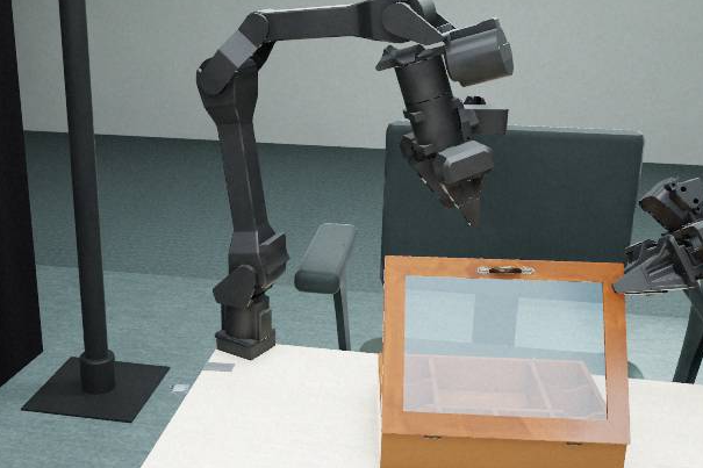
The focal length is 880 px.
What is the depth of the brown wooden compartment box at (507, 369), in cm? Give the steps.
Real size ≈ 26.6 cm
Edge pixels: (377, 365), (627, 373)
Size in the image = √((627 − 377)² + (373 − 365)²) = 250 px
Distance = focal length × real size ÷ size in the image = 880 × 26.6 ÷ 250 = 93.6 cm
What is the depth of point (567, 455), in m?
0.94
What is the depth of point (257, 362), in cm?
121.4
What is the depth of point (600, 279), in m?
0.97
